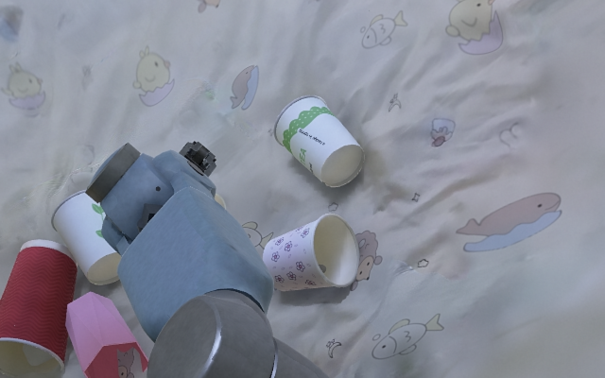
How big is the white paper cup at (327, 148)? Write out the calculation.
Real size ~ 10.0 cm
Opposite edges: (285, 106), (355, 176)
Size in the image = sqrt((355 - 285)**2 + (176 - 106)**2) = 99 px
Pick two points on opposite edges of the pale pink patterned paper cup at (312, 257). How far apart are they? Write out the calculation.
Real size ~ 6.4 cm
Opposite edges: (298, 227), (327, 287)
Size in the image = sqrt((327 - 298)**2 + (287 - 227)**2) = 67 px
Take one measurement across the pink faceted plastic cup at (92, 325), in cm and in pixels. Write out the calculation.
Real size ~ 8.5 cm
Opposite edges: (77, 298), (118, 370)
Size in the image = sqrt((118 - 77)**2 + (370 - 298)**2) = 83 px
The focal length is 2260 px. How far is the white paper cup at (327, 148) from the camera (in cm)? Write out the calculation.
Distance = focal length * real size / size in the image = 2260 * 10.0 / 99 = 228.3 cm
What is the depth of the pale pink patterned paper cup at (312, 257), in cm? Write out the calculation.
Distance = focal length * real size / size in the image = 2260 * 6.4 / 67 = 215.9 cm
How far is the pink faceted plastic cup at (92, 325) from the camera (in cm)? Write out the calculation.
Distance = focal length * real size / size in the image = 2260 * 8.5 / 83 = 231.4 cm
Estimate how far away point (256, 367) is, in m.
1.58
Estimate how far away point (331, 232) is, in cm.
222.3
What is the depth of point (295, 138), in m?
2.26
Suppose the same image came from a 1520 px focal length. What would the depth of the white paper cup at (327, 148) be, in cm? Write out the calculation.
Distance = focal length * real size / size in the image = 1520 * 10.0 / 99 = 153.5 cm
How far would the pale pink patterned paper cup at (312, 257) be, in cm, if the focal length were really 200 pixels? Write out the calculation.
Distance = focal length * real size / size in the image = 200 * 6.4 / 67 = 19.1 cm
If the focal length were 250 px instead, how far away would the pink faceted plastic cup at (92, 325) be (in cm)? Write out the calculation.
Distance = focal length * real size / size in the image = 250 * 8.5 / 83 = 25.6 cm
